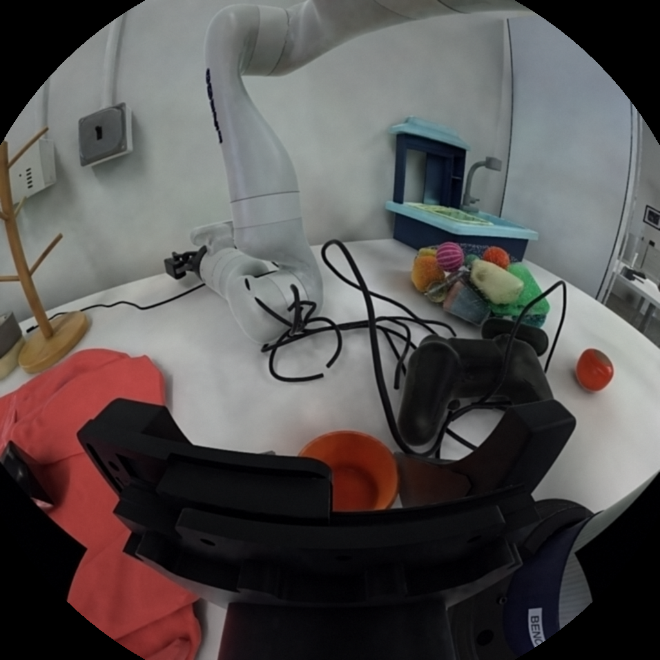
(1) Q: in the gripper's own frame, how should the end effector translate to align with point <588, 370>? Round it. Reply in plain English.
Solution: Lining up the fingers on point <588, 370> means moving them 31 cm right and 1 cm up.
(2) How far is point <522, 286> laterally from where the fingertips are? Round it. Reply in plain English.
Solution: The horizontal offset in the image from the tool tip to point <522, 286> is 25 cm right.
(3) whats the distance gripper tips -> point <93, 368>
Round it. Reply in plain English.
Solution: Distance from the fingertips to point <93, 368>: 28 cm.
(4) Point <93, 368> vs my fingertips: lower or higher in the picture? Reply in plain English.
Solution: Point <93, 368> is higher in the picture.
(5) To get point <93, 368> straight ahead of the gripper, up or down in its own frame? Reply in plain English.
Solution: To aim directly at point <93, 368>, the end effector must shift, in its own frame, up.
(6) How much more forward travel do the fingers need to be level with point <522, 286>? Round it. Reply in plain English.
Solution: The fingertips would draw even with point <522, 286> after a forward move of 18 cm.
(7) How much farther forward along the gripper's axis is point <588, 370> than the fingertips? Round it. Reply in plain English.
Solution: To be level with point <588, 370>, the gripper must still advance 6 cm.
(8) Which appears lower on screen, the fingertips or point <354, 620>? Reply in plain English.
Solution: In the image, point <354, 620> appears lower than the fingertips.
